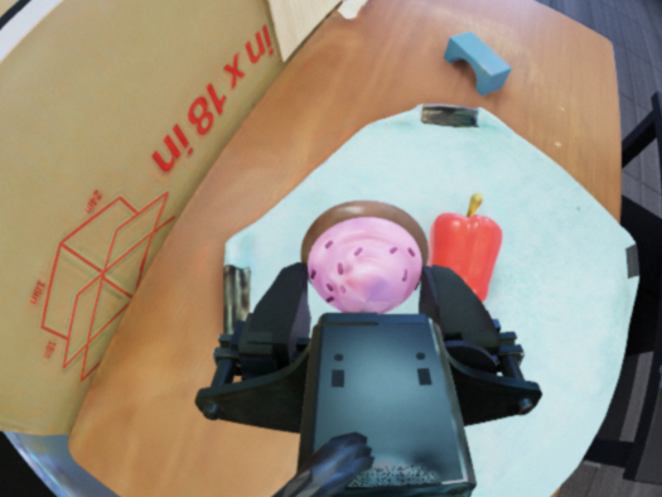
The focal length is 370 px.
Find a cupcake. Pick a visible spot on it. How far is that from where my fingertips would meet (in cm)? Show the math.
Where the fingertips would meet: at (365, 280), depth: about 15.1 cm
Cupcake: at (375, 240), depth: about 13.4 cm
Ahead = object depth - fingertip depth = 13.4 - 15.1 = -1.7 cm
Right of the fingertips: about 0.3 cm
Down from the fingertips: about -1.7 cm
Straight-line distance = sqrt(ahead^2 + right^2 + down^2) = sqrt((-1.7)^2 + 0.3^2 + (-1.7)^2) = 2.4 cm
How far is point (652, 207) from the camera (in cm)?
111.7
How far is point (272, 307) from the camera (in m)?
0.12
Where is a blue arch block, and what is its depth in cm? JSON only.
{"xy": [473, 48], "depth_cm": 30.8}
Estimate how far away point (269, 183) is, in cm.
27.4
